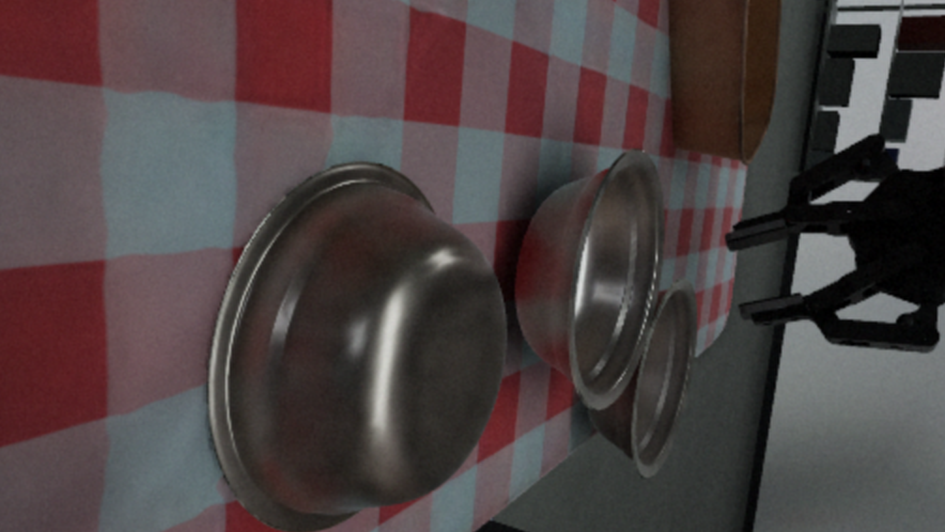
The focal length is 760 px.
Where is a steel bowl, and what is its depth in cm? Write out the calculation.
Pixel: (299, 375)
Edges: (225, 478), (466, 237)
Size in the image = sqrt((466 - 225)**2 + (478 - 237)**2) = 341 px
True size ~ 10.7 cm
Distance = focal length * true size / size in the image = 760 * 10.7 / 341 = 23.8 cm
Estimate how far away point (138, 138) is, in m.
0.187
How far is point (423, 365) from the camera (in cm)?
23.2
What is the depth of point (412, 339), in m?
0.225
